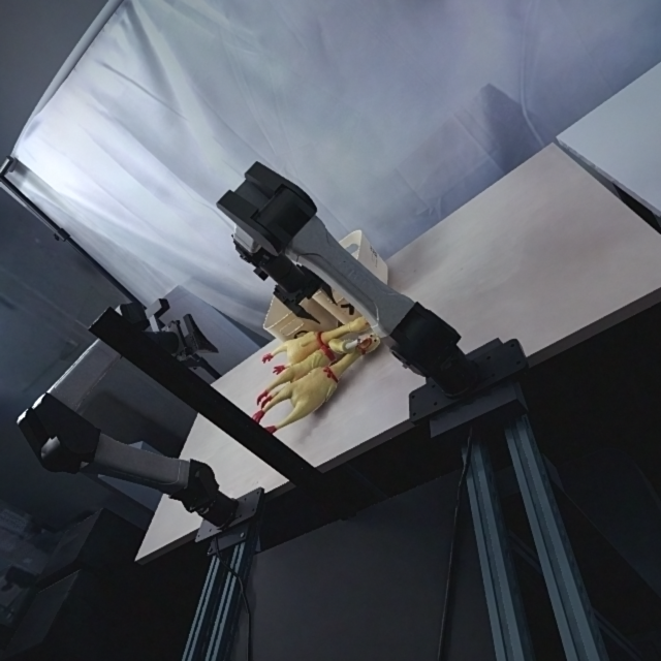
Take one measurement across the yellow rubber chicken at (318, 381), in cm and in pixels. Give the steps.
Actual size ≈ 7.7 cm
Opposite edges: (311, 370), (329, 397)
Size in pixels = √((329 − 311)² + (397 − 370)²) = 32 px
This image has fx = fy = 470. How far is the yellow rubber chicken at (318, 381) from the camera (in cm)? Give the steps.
Distance from the camera = focal length × actual size / size in pixels = 470 × 7.7 / 32 = 113.1 cm
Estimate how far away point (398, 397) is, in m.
0.936
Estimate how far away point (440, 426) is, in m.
0.710
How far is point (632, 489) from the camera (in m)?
1.014
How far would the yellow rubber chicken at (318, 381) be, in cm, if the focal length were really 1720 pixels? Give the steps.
Distance from the camera = focal length × actual size / size in pixels = 1720 × 7.7 / 32 = 413.9 cm
